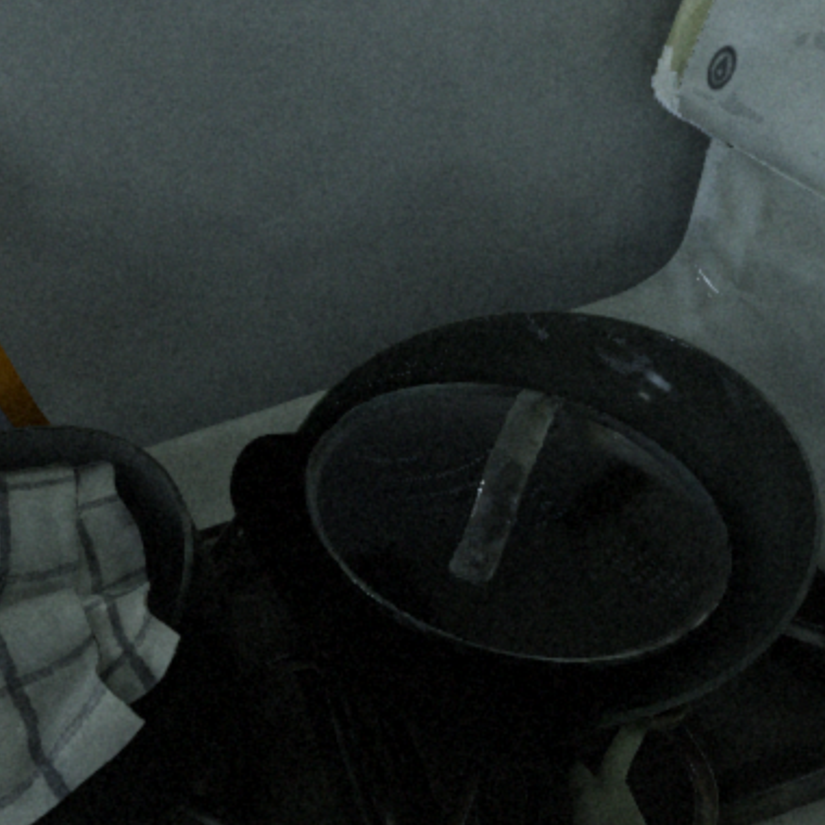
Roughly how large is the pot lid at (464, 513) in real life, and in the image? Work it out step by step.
True size ≈ 16.6 cm
Edge pixels: (304, 473), (729, 579)
Size in pixels = √((729 - 304)² + (579 - 473)²) = 438 px
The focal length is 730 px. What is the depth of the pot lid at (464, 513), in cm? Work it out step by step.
Depth = focal length × true size / size in pixels = 730 × 16.6 / 438 = 27.7 cm
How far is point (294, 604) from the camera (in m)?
0.258
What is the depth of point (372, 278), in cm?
44.2
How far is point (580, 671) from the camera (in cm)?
24.2
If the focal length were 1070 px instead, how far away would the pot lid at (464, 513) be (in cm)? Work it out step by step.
Depth = focal length × true size / size in pixels = 1070 × 16.6 / 438 = 40.6 cm
